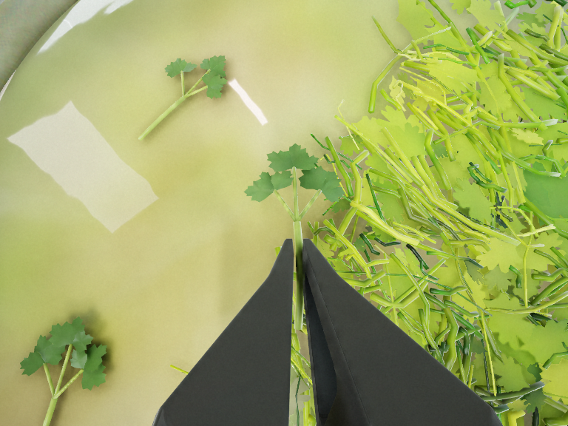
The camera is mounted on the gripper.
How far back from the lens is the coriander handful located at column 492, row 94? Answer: approx. 179 millimetres
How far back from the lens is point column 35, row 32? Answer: approx. 195 millimetres
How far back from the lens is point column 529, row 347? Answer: approx. 140 millimetres
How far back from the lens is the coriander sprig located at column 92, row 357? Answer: approx. 139 millimetres
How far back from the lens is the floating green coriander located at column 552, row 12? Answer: approx. 201 millimetres
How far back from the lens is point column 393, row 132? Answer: approx. 172 millimetres
